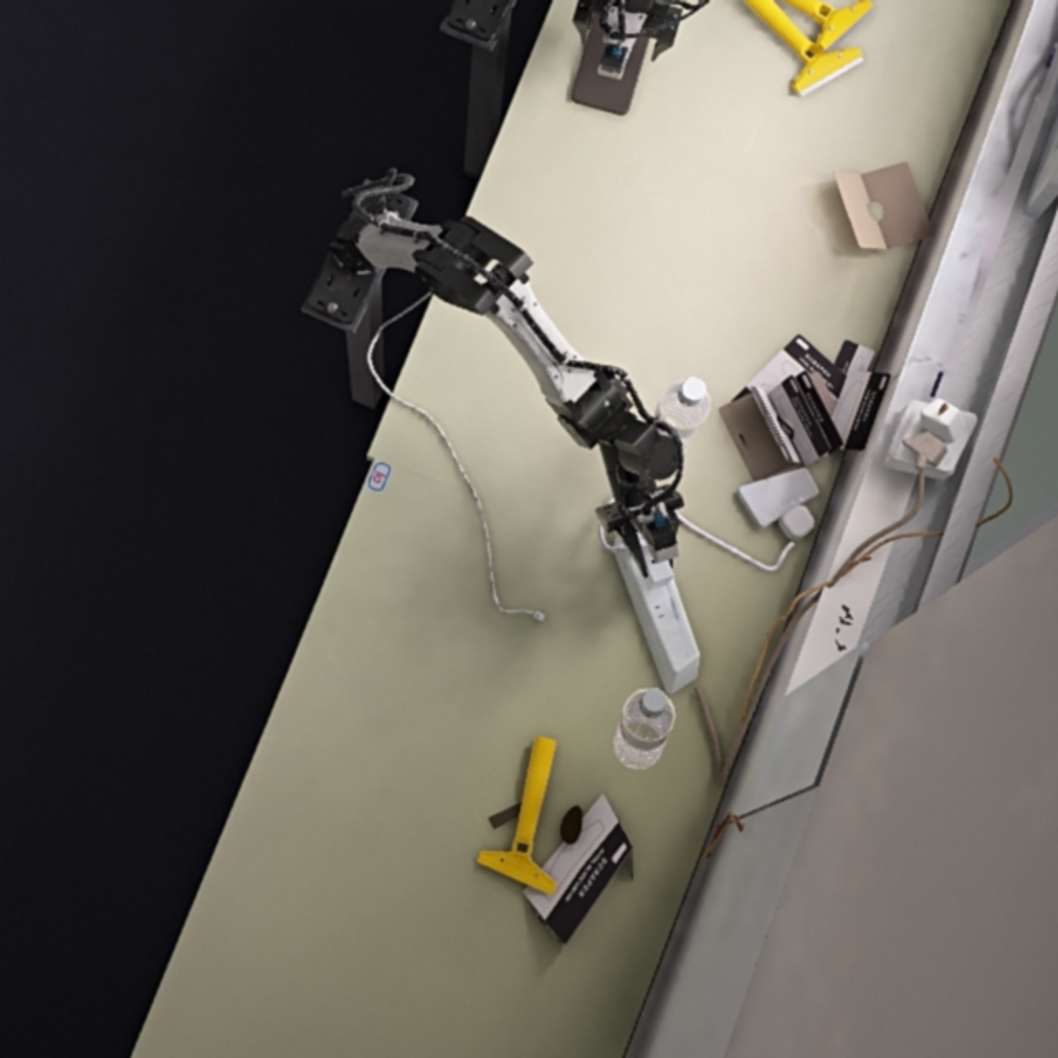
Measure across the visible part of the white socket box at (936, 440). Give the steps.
True size ≈ 8.7 cm
Edges: (896, 427), (963, 450)
Apparent size = √((963 - 896)² + (450 - 427)²) = 71 px
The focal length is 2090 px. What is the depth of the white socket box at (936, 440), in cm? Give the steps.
Distance from the camera = focal length × true size / apparent size = 2090 × 8.7 / 71 = 256.1 cm
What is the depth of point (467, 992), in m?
2.722
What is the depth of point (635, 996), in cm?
270.7
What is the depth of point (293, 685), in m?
2.818
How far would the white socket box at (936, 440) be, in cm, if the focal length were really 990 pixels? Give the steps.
Distance from the camera = focal length × true size / apparent size = 990 × 8.7 / 71 = 121.3 cm
